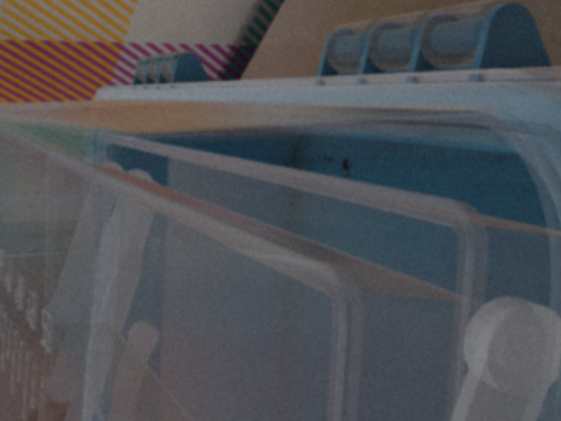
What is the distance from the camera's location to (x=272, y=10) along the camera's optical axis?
0.70 metres

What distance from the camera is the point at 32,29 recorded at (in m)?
0.67

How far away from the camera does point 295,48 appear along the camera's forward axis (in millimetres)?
612

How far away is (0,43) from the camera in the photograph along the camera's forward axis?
682 mm

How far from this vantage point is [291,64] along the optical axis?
0.62 m

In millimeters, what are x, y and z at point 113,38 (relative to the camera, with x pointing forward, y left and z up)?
(701, 119, 122)

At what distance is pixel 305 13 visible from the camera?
1.953ft

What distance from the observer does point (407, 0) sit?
1.584 feet

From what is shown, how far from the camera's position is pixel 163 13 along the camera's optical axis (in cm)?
68.3

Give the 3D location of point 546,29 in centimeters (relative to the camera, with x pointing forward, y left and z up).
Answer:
(38.5, -10.3, 7.0)

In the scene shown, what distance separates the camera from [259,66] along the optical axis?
26.42 inches
